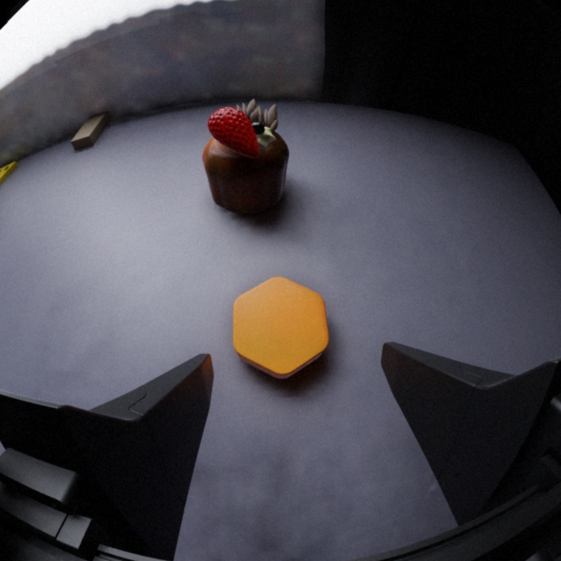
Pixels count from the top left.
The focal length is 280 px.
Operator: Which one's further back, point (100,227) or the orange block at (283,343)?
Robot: point (100,227)
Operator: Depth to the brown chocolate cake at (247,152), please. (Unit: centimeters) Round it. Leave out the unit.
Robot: 14
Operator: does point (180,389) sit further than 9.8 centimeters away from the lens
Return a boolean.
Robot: false
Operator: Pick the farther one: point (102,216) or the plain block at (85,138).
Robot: plain block at (85,138)
